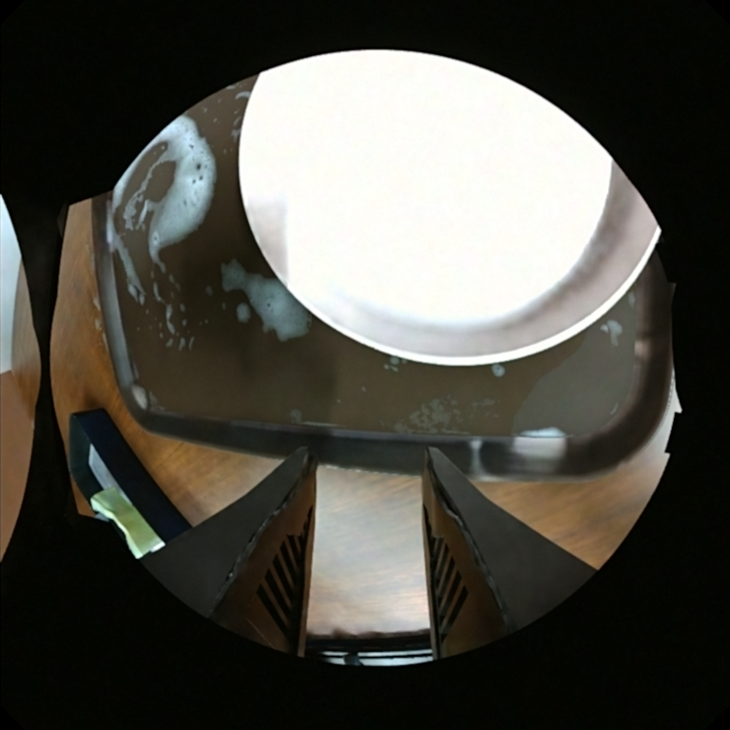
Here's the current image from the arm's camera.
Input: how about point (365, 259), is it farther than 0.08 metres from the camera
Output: yep
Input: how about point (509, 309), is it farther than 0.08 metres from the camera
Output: yep
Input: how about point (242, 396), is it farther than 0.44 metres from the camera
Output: nope
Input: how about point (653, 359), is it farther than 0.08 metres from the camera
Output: yep
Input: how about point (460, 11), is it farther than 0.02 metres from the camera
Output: nope
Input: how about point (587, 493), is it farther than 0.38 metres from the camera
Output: nope
